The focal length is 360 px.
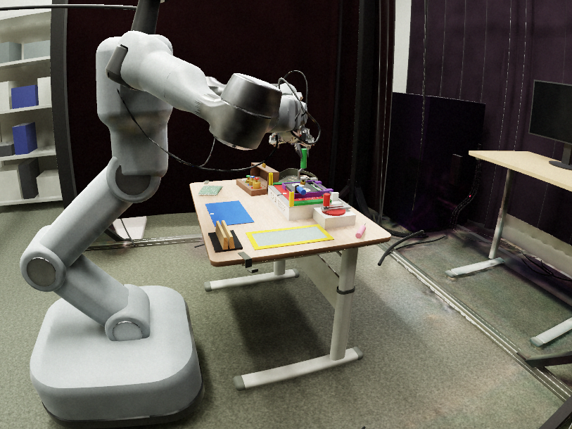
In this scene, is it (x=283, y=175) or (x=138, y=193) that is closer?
(x=138, y=193)

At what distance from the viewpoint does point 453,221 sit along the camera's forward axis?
2590mm

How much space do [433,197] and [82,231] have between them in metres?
2.290

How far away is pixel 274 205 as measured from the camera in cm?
140.6

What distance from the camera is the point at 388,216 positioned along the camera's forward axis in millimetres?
2778

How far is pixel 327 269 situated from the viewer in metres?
1.389

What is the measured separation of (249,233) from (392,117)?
1918mm

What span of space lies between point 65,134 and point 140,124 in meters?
1.421

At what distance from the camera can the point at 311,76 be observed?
230.8 centimetres

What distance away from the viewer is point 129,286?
116.9cm

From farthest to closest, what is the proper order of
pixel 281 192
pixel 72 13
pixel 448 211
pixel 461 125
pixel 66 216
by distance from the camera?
1. pixel 448 211
2. pixel 461 125
3. pixel 72 13
4. pixel 281 192
5. pixel 66 216

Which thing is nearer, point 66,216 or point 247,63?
point 66,216

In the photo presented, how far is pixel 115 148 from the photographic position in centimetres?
85.1

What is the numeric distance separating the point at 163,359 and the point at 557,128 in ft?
6.940

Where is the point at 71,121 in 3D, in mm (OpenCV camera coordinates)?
(-1401, -585, 1977)

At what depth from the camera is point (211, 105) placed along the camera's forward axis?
53.7 centimetres

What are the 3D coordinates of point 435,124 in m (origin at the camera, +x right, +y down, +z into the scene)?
(1.036, -0.618, 2.259)
